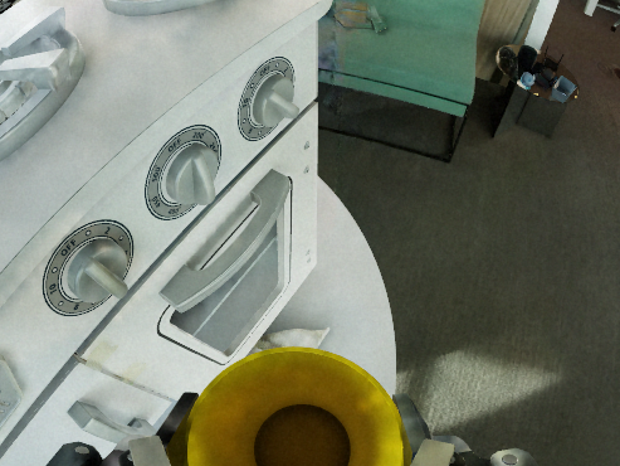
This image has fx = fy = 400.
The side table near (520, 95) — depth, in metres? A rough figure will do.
1.62 m

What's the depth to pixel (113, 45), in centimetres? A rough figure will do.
20 cm

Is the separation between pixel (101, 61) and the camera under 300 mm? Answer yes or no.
Yes

